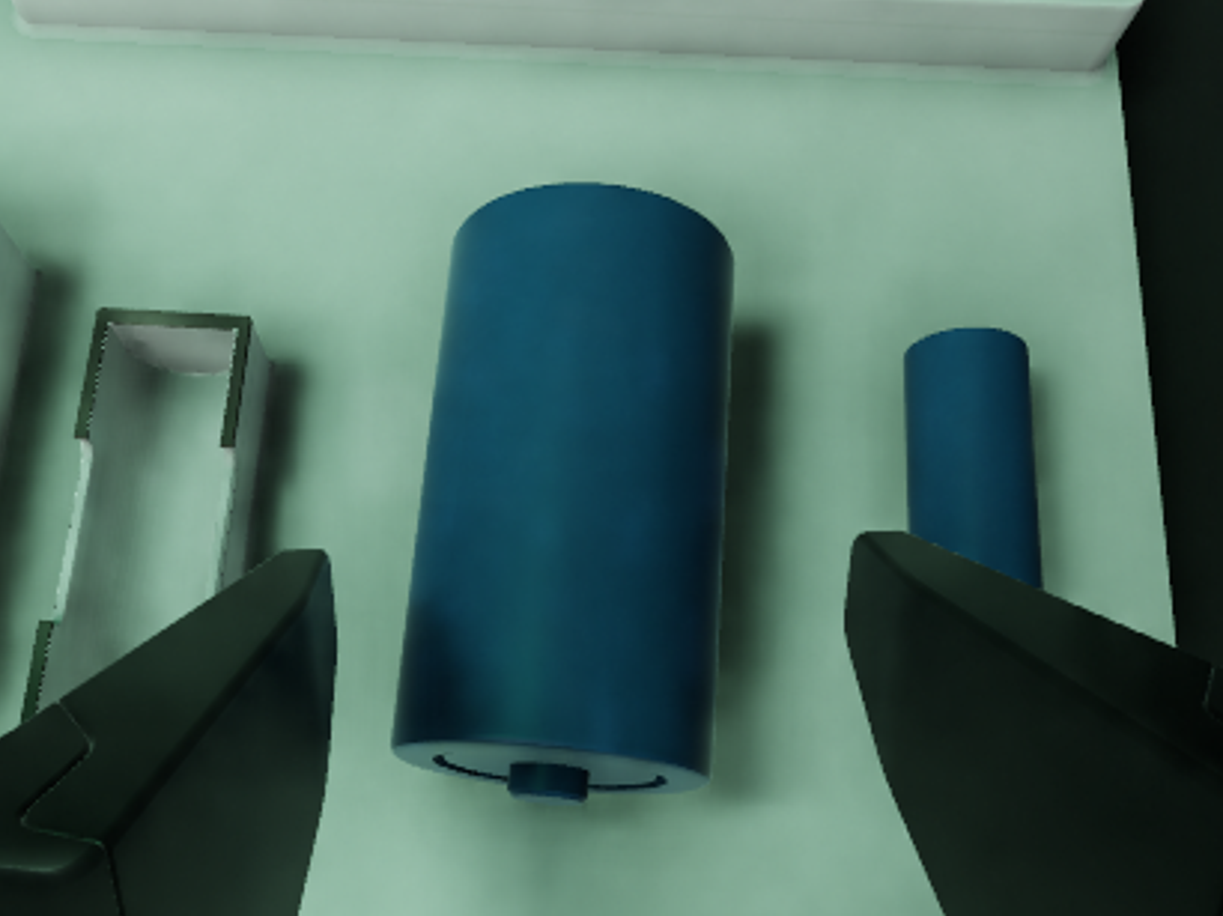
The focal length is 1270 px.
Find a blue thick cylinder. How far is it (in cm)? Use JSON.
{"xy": [538, 323], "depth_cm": 12.7}
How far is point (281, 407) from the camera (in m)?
0.159
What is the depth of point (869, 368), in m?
0.159
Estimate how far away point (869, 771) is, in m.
0.143
